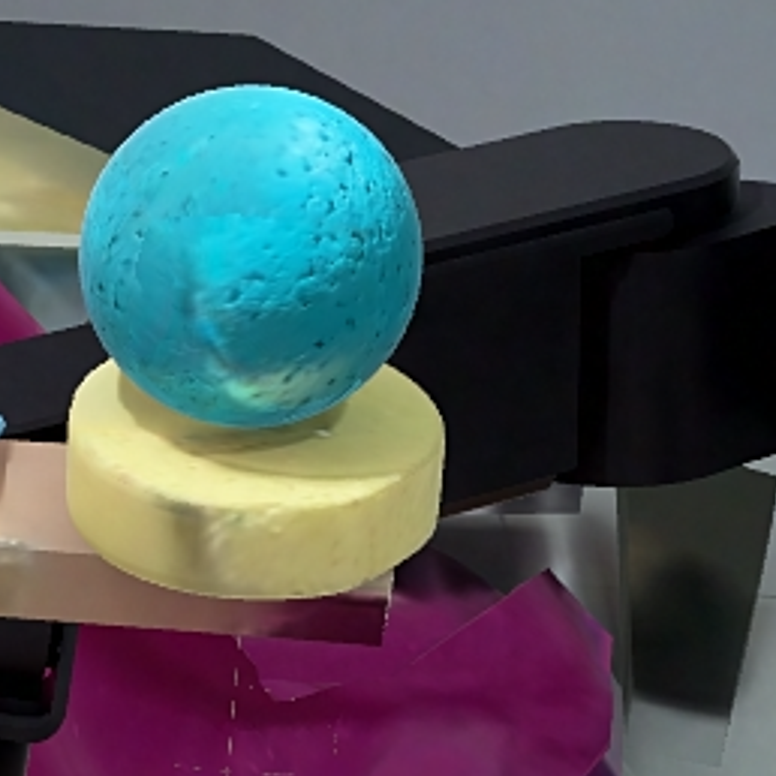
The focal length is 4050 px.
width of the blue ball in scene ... 8.8 centimeters
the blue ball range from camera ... 102.1 centimeters
